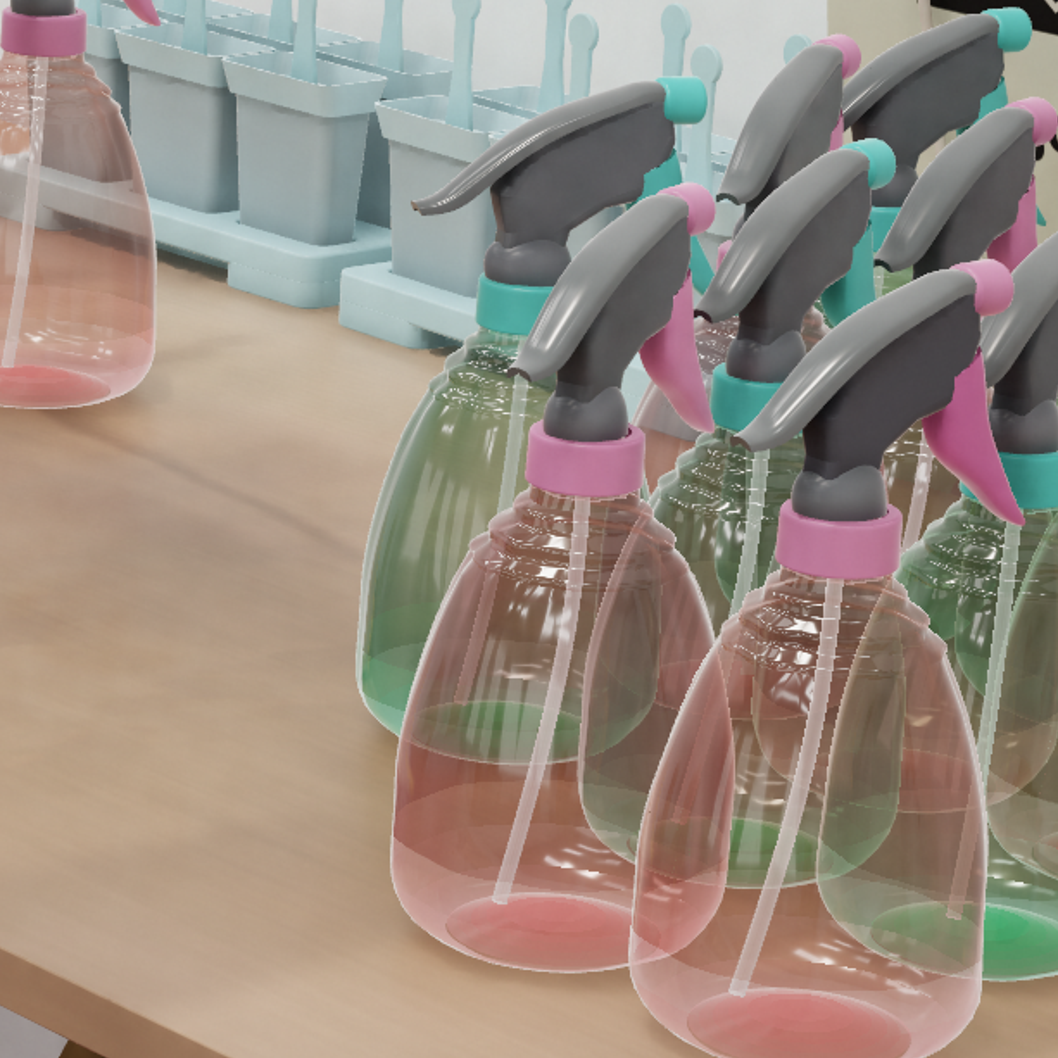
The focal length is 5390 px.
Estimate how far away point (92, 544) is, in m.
1.732
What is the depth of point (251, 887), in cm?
142.8
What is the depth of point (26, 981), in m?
1.368
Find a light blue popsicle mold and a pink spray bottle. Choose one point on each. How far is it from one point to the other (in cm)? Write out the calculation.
Light blue popsicle mold: pixel (403, 320), depth ≈ 200.3 cm
Pink spray bottle: pixel (45, 320), depth ≈ 186.7 cm
Gap in the image plane ≈ 12.4 cm
Depth gap = 200.3 − 186.7 = 13.6 cm
Distance = √(gap in the image plane² + depth gap²) = √(12.4² + 13.6²) = 18.4 cm
